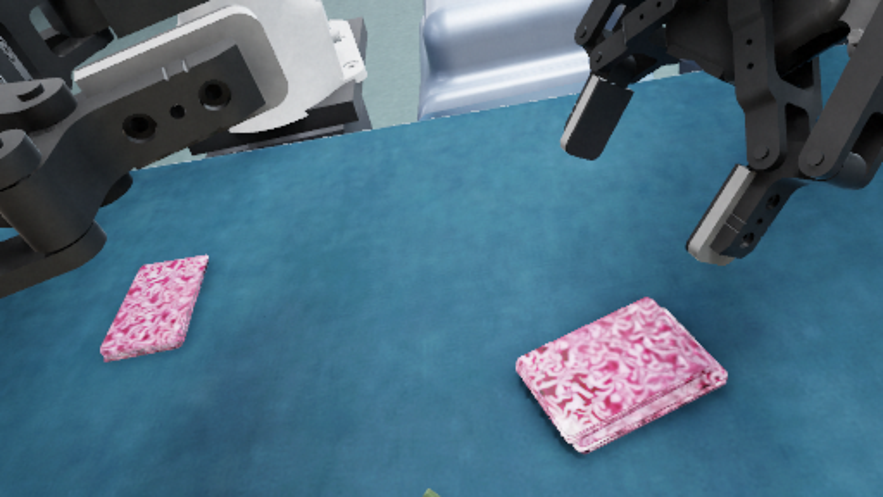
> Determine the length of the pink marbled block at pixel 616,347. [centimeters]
It measures roughly 8.8 cm.
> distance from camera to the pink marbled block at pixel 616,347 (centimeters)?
35.8 cm, roughly.
